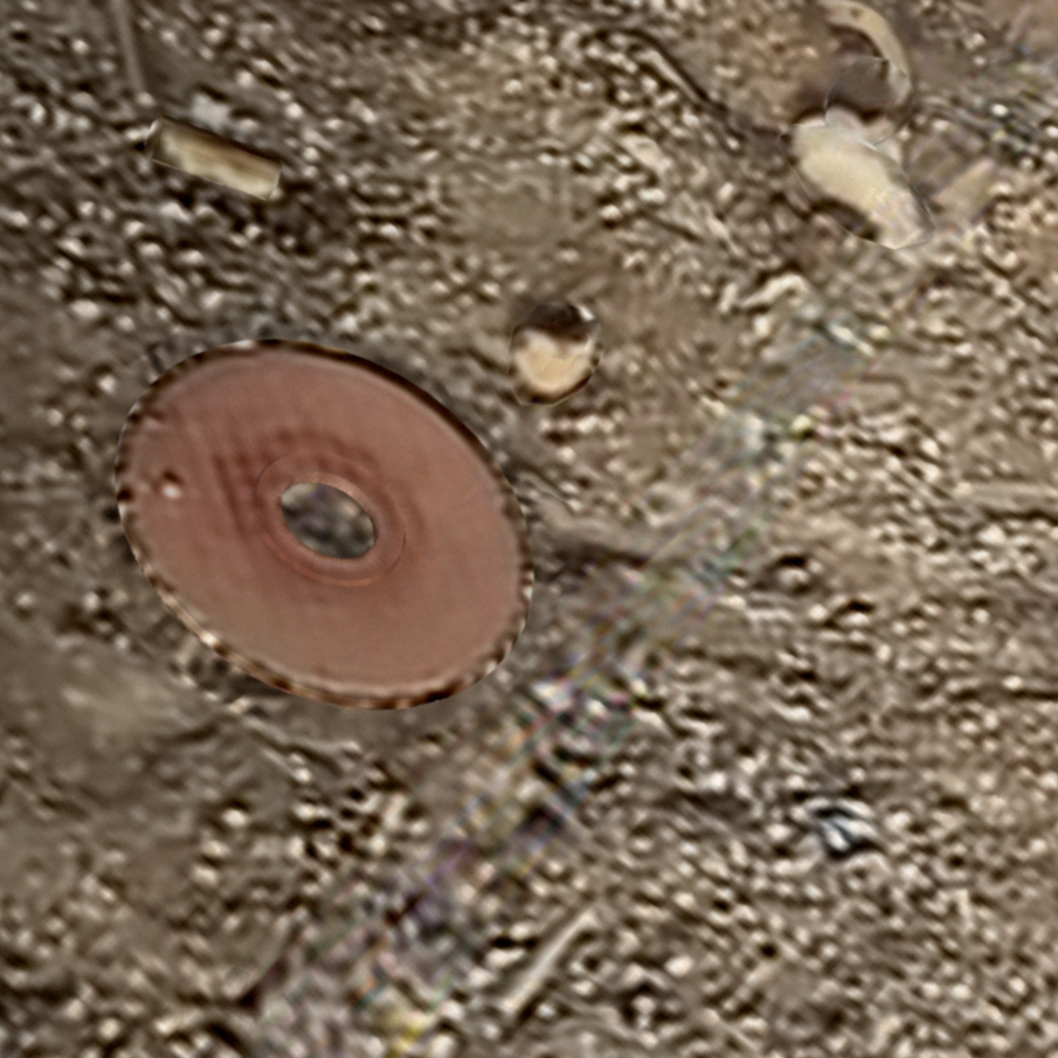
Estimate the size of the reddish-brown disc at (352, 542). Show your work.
True size ≈ 6.8 cm
Opposite edges: (133, 405), (515, 644)
Size in pixels = sqrt((515 - 133)^2 + (644 - 405)^2) = 451 px
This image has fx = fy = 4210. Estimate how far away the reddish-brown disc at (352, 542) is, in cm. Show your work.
Distance from the camera = focal length * true size / size in pixels = 4210 * 6.8 / 451 = 63.5 cm
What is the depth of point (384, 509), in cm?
64.3
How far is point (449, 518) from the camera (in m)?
0.647
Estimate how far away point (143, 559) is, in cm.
61.8
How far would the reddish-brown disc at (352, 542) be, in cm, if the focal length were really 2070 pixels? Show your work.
Distance from the camera = focal length * true size / size in pixels = 2070 * 6.8 / 451 = 31.2 cm
